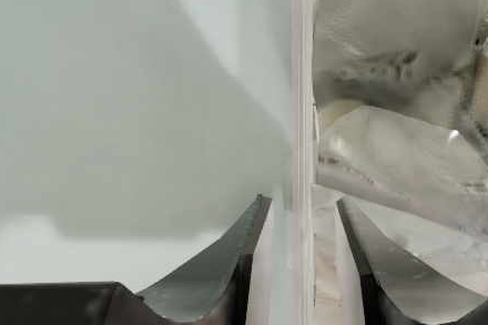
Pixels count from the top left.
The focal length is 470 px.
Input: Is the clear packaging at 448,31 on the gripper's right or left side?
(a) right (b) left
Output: a
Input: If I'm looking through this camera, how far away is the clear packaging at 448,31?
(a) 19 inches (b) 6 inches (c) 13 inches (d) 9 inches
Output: b
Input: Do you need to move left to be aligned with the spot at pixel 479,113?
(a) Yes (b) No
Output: b
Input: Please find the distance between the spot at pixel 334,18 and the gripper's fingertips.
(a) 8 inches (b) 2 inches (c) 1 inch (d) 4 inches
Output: b
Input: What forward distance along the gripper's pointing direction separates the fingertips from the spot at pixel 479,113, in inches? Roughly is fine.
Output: 1 inch
